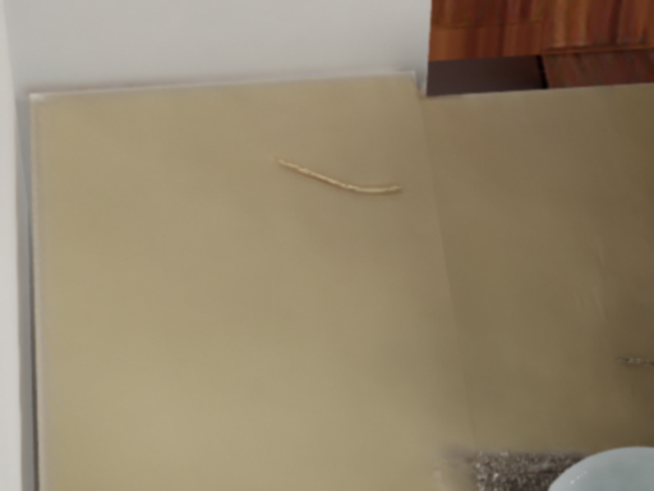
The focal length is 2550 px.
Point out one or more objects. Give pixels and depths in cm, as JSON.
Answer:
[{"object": "bottle brush", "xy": [557, 471], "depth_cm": 235.1}]

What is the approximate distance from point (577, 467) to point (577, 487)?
0.02 metres

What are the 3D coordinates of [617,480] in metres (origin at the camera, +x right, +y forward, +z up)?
(0.265, 2.318, -0.213)

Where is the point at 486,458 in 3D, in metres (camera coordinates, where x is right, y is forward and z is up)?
(0.146, 2.342, -0.196)

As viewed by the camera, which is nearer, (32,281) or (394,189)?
(394,189)

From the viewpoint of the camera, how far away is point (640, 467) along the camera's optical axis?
2313 millimetres

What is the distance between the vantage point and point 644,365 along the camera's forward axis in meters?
2.45

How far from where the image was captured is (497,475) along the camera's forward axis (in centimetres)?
233.2

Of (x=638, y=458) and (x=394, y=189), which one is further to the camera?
(x=394, y=189)

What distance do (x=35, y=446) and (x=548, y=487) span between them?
1.959ft

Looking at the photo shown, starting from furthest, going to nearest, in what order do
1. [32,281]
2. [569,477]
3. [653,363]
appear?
[32,281]
[653,363]
[569,477]

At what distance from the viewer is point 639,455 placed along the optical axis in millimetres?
2310

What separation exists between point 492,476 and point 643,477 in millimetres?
137

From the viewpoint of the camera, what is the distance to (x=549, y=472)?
235.0 centimetres

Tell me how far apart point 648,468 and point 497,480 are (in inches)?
5.42

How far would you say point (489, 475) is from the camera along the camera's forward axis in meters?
2.34

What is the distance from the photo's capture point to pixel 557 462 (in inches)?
92.64

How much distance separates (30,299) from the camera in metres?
2.75
